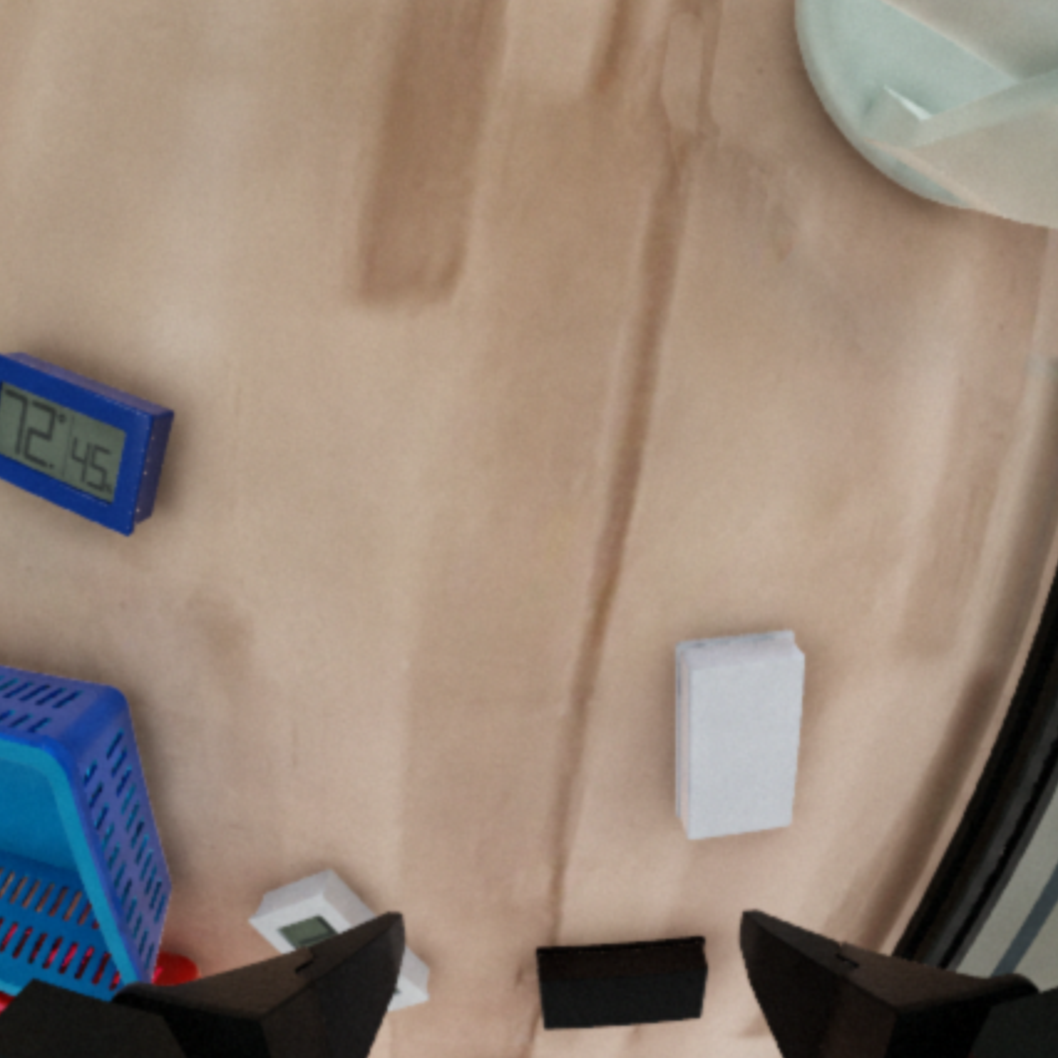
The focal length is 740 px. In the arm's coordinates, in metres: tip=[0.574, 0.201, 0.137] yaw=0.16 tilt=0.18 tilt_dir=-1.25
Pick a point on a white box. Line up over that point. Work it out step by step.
White box: pixel (753, 689)
Going straight down, the gripper lands at: (565, 804)
Offset right in the image ≈ 0.047 m
Offset up in the image ≈ 0.046 m
Image right, in the arm's axes = (cos(yaw), sin(yaw)) = (cos(0.16), sin(0.16)) = (0.987, 0.159)
Image up, in the arm's axes = (-sin(yaw), cos(yaw)) = (-0.159, 0.987)
Move = offset right × image right + offset up × image up = 0.047 × (0.987, 0.159) + 0.046 × (-0.159, 0.987) = (0.039, 0.053) m
New position = tip + move = (0.574, 0.201) + (0.039, 0.053) = (0.613, 0.254) m
Distance to move = √(0.039² + 0.053²) = 0.066 m
Already lined up (within 0.02 m)? 0.066 ≥ 0.02, so no
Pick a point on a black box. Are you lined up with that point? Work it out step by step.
Black box: pixel (644, 982)
Going straight down, the gripper lands at: (565, 804)
Offset right in the image ≈ 0.026 m
Offset up in the image ≈ -0.066 m
Image right, in the arm's axes = (cos(yaw), sin(yaw)) = (cos(0.16), sin(0.16)) = (0.987, 0.159)
Image up, in the arm's axes = (-sin(yaw), cos(yaw)) = (-0.159, 0.987)
Move = offset right × image right + offset up × image up = 0.026 × (0.987, 0.159) + (-0.066) × (-0.159, 0.987) = (0.036, -0.061) m
New position = tip + move = (0.574, 0.201) + (0.036, -0.061) = (0.610, 0.140) m
Distance to move = √(0.036² + (-0.061)²) = 0.071 m
Lined up (within 0.02 m)? 0.071 ≥ 0.02, so no
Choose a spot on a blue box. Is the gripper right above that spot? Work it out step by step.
Blue box: pixel (95, 445)
Going straight down, the gripper lands at: (565, 804)
Offset right in the image ≈ -0.118 m
Offset up in the image ≈ 0.110 m
Image right, in the arm's axes = (cos(yaw), sin(yaw)) = (cos(0.16), sin(0.16)) = (0.987, 0.159)
Image up, in the arm's axes = (-sin(yaw), cos(yaw)) = (-0.159, 0.987)
Move = offset right × image right + offset up × image up = -0.118 × (0.987, 0.159) + 0.110 × (-0.159, 0.987) = (-0.134, 0.090) m
New position = tip + move = (0.574, 0.201) + (-0.134, 0.090) = (0.440, 0.291) m
Distance to move = √((-0.134)² + 0.090²) = 0.161 m
Lined up (within 0.02 m)? 0.161 ≥ 0.02, so no
